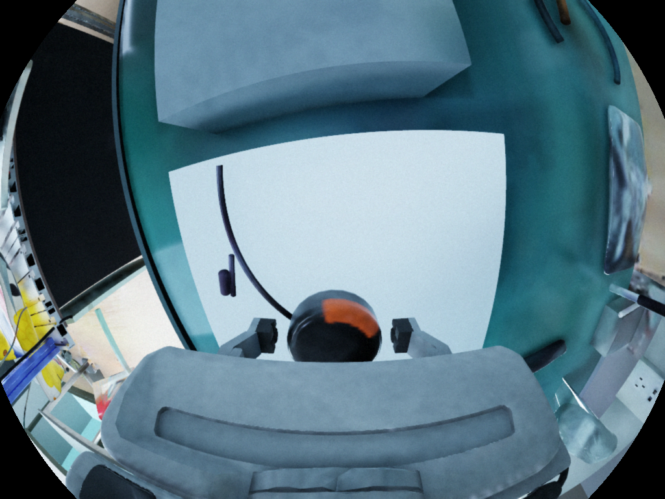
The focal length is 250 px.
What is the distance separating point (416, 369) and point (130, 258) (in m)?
0.648

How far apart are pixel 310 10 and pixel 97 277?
58.3 centimetres

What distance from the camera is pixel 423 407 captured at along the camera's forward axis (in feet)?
0.255

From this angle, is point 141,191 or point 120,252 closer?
point 141,191

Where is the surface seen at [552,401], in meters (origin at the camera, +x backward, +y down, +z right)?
(-0.256, 0.278, 0.402)

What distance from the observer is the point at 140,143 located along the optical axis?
12.8 centimetres

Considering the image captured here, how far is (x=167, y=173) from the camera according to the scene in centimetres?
13.7

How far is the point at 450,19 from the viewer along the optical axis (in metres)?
0.061

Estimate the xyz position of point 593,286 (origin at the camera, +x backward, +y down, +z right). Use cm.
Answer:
(-17.6, 4.6, 31.8)

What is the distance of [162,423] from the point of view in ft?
0.209

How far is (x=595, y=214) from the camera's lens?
0.147 m

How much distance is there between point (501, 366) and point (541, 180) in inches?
5.83

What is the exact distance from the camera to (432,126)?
13.1 cm

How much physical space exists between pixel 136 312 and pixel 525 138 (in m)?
1.617

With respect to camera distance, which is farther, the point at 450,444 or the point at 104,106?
the point at 104,106

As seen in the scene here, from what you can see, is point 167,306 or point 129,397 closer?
point 129,397

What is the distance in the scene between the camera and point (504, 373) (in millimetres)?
86
